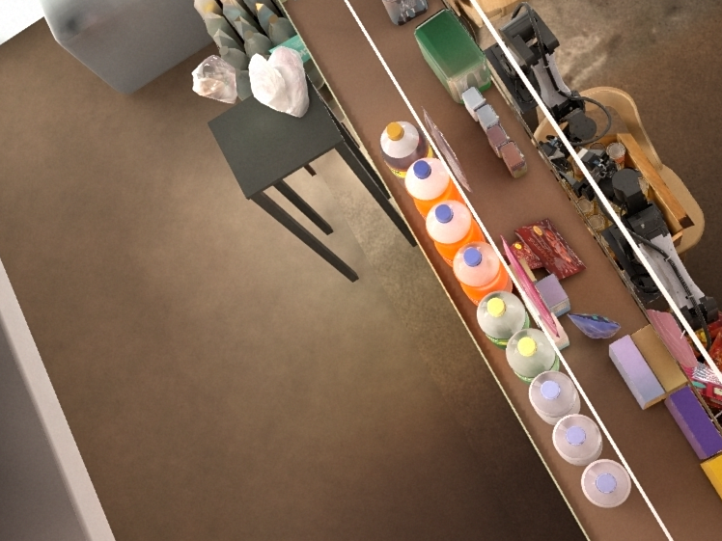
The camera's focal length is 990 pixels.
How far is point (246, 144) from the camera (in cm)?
274.7
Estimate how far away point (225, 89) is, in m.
2.528
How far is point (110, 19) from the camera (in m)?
3.775
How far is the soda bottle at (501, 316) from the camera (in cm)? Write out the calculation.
Real size ≈ 8.9 cm
Opposite edges: (483, 332), (521, 300)
Size in pixels = √((521 − 483)² + (332 − 300)²) = 50 px
Depth = focal length × real size ÷ size in pixels = 990 × 8.9 ÷ 50 = 176.2 cm
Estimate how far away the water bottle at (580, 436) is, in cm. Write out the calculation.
Real size ≈ 8.0 cm
Opposite edges: (561, 456), (594, 423)
Size in pixels = √((594 − 561)² + (456 − 423)²) = 47 px
Depth = focal length × real size ÷ size in pixels = 990 × 8.0 ÷ 47 = 168.5 cm
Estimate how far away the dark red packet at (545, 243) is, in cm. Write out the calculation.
Real size ≈ 13.4 cm
Opposite edges: (531, 224), (570, 275)
Size in pixels = √((570 − 531)² + (275 − 224)²) = 64 px
Depth = focal length × real size ÷ size in pixels = 990 × 13.4 ÷ 64 = 207.3 cm
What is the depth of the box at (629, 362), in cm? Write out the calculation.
Real size ≈ 14.6 cm
Opposite edges: (616, 340), (655, 403)
Size in pixels = √((655 − 616)² + (403 − 340)²) = 74 px
Depth = focal length × real size ÷ size in pixels = 990 × 14.6 ÷ 74 = 195.3 cm
